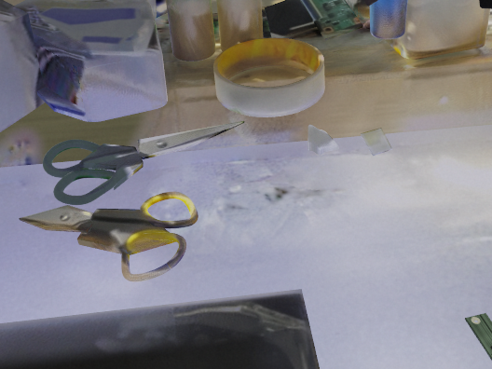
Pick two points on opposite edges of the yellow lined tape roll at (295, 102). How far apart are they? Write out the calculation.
True size ~ 8.2 cm
Edges: (214, 77), (324, 77)
Size in the image = 324 - 214 = 110 px
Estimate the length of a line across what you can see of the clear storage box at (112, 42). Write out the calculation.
True size ~ 9.0 cm
Edges: (38, 59), (157, 32)
Size in the image = sqrt((157 - 38)**2 + (59 - 32)**2) = 122 px
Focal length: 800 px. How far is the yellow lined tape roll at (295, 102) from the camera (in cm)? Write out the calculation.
Distance = focal length * true size / size in the image = 800 * 8.2 / 110 = 59.6 cm
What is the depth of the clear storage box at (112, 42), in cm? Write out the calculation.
Distance = focal length * true size / size in the image = 800 * 9.0 / 122 = 59.0 cm
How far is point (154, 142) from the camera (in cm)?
54.1
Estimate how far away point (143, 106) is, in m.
0.596
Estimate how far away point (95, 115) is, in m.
0.584
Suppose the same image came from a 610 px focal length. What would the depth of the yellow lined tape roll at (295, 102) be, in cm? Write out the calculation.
Distance = focal length * true size / size in the image = 610 * 8.2 / 110 = 45.5 cm
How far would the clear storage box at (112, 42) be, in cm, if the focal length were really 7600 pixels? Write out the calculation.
Distance = focal length * true size / size in the image = 7600 * 9.0 / 122 = 560.7 cm
